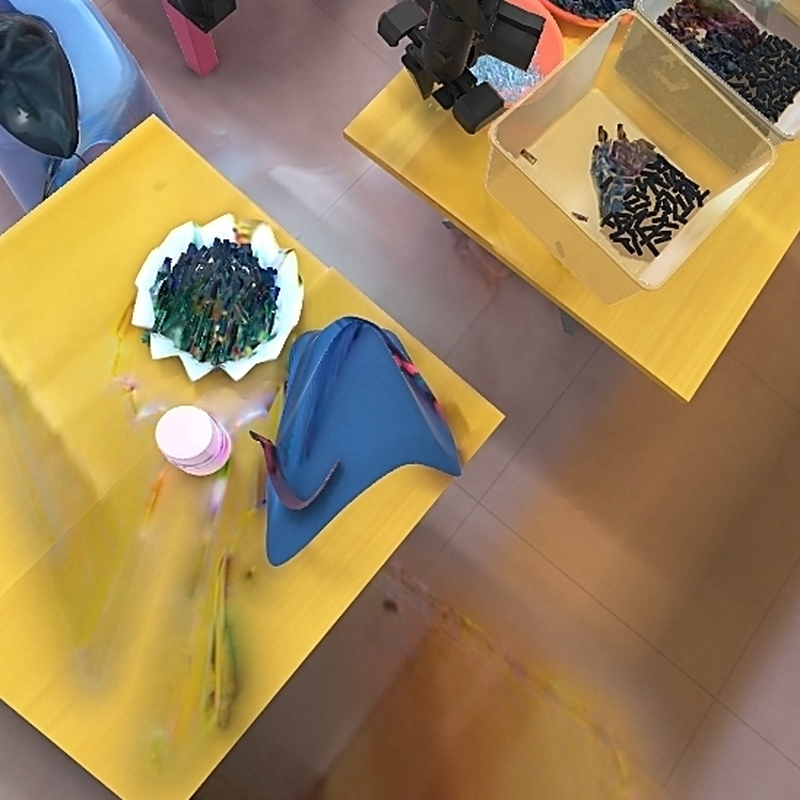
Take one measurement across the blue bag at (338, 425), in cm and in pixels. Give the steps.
True size ≈ 21.1 cm
Opposite edges: (265, 462), (425, 382)
Apparent size = √((425 - 265)² + (462 - 382)²) = 179 px
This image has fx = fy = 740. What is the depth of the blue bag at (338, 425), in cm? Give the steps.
Distance from the camera = focal length · true size / apparent size = 740 · 21.1 / 179 = 87.2 cm
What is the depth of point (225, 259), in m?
0.908
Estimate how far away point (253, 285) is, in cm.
90.8
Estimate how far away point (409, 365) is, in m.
0.903
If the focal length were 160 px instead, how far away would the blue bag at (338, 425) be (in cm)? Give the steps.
Distance from the camera = focal length · true size / apparent size = 160 · 21.1 / 179 = 18.9 cm
